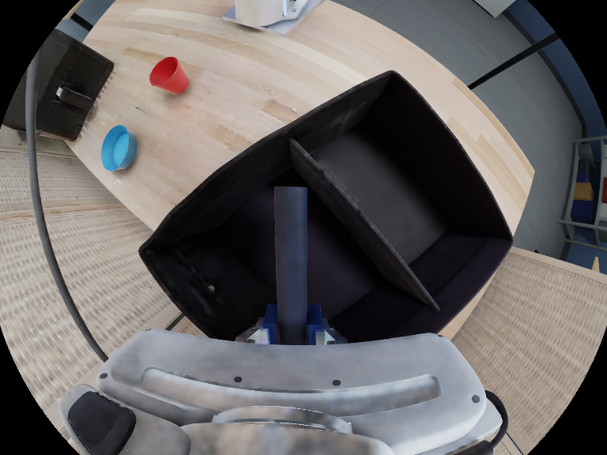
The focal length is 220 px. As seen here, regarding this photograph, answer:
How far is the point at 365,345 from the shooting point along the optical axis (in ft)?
0.359

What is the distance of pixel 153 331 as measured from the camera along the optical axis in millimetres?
107

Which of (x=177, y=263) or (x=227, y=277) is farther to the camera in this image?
(x=227, y=277)

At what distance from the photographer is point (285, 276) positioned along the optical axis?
0.470 feet

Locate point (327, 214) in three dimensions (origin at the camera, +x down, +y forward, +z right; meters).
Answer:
(-0.026, 0.429, 0.047)

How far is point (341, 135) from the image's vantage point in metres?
0.401

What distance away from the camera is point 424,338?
0.108 metres

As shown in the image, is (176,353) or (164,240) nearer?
(176,353)

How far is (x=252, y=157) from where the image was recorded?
22.8cm

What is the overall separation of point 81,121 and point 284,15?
0.678m

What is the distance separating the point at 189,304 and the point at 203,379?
175 millimetres

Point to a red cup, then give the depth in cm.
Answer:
(170, 76), 36.9 cm

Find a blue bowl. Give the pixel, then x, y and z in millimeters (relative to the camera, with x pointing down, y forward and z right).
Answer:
(114, 159), at (-183, 416, -505)

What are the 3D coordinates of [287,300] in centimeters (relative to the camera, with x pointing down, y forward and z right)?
(5.0, 14.5, -1.1)

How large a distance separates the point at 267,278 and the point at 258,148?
0.297 metres

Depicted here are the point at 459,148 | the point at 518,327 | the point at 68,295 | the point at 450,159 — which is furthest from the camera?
the point at 518,327

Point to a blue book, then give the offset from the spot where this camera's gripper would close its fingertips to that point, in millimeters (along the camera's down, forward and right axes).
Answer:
(286, 200), offset (-92, -46, -3)

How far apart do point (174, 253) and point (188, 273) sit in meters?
0.033

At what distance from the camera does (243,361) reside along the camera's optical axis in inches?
3.76

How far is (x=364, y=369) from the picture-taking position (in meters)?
0.090
